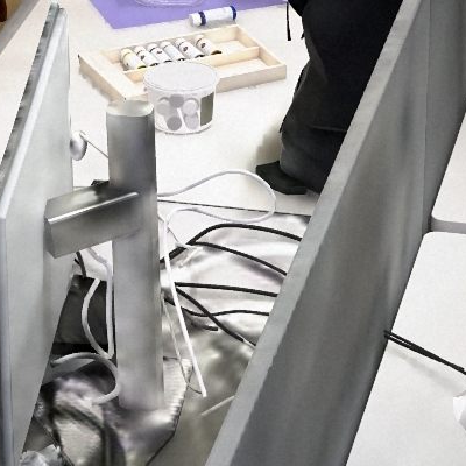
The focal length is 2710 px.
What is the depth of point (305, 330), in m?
2.962
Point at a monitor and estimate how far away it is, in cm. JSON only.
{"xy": [154, 393], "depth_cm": 342.4}
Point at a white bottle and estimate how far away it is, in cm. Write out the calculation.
Position in the image: (213, 18)
Opposite edges: (200, 18), (236, 12)
Span in pixels = sqrt((236 - 200)^2 + (18 - 12)^2) = 36 px
Physical span: about 6.4 cm
Depth = focal length * physical span / span in pixels = 2710 * 6.4 / 36 = 481.8 cm
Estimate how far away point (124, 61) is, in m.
4.362
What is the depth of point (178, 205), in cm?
395.0
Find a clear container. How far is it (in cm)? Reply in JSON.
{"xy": [189, 105], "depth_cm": 413.0}
